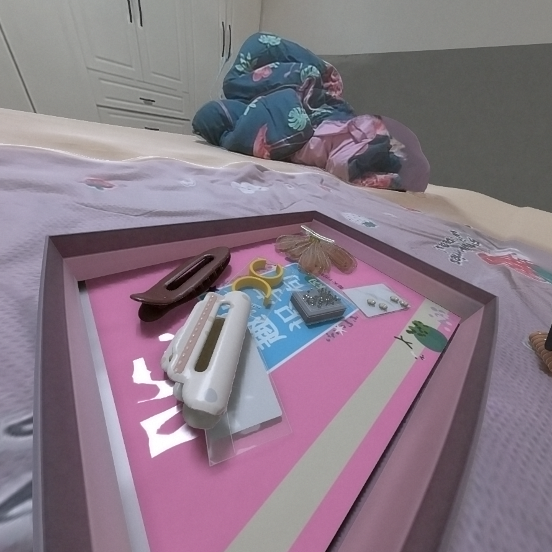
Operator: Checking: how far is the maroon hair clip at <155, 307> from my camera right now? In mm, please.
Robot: 143 mm
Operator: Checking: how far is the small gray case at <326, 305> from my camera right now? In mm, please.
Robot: 174 mm
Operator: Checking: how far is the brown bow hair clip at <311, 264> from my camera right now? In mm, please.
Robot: 218 mm
